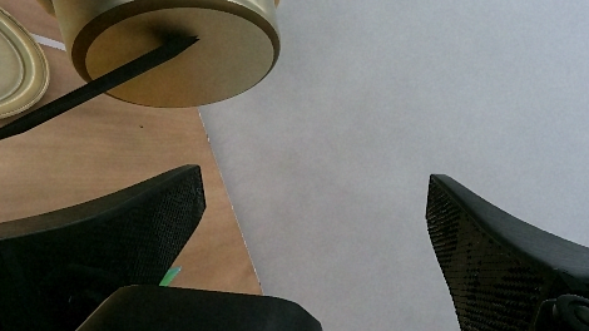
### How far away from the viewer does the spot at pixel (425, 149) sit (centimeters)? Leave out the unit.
33.5

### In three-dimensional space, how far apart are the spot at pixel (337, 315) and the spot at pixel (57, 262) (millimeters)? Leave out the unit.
392

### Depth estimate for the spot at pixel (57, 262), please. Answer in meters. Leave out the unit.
0.072

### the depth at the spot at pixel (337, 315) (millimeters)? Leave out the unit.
409

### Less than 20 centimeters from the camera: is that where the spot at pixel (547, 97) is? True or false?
False.

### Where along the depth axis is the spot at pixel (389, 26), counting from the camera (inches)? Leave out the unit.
13.9

